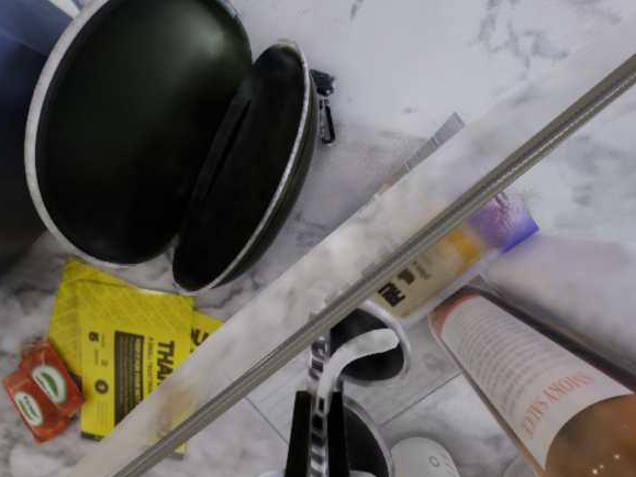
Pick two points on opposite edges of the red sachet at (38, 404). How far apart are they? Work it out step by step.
Physical span ~ 6.8 cm
Edges: (17, 371), (57, 435)
Span in pixels = sqrt((57 - 17)**2 + (435 - 371)**2) = 75 px
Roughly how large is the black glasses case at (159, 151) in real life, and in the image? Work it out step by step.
Physical span ~ 16.2 cm
Edges: (93, 262), (239, 19)
Span in pixels = sqrt((239 - 93)**2 + (262 - 19)**2) = 283 px
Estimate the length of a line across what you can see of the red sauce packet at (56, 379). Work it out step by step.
Physical span ~ 6.4 cm
Edges: (30, 350), (80, 406)
Span in pixels = sqrt((80 - 30)**2 + (406 - 350)**2) = 75 px
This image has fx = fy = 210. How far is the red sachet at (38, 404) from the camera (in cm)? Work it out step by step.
Depth = focal length * physical span / span in pixels = 210 * 6.8 / 75 = 19.0 cm
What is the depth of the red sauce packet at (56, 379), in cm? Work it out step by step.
Depth = focal length * physical span / span in pixels = 210 * 6.4 / 75 = 17.9 cm
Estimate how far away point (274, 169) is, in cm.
15.1
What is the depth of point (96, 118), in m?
0.114
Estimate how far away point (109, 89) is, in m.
0.112
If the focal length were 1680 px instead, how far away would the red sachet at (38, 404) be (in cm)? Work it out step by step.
Depth = focal length * physical span / span in pixels = 1680 * 6.8 / 75 = 152.3 cm
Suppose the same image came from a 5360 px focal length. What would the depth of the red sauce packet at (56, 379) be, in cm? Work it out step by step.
Depth = focal length * physical span / span in pixels = 5360 * 6.4 / 75 = 457.4 cm
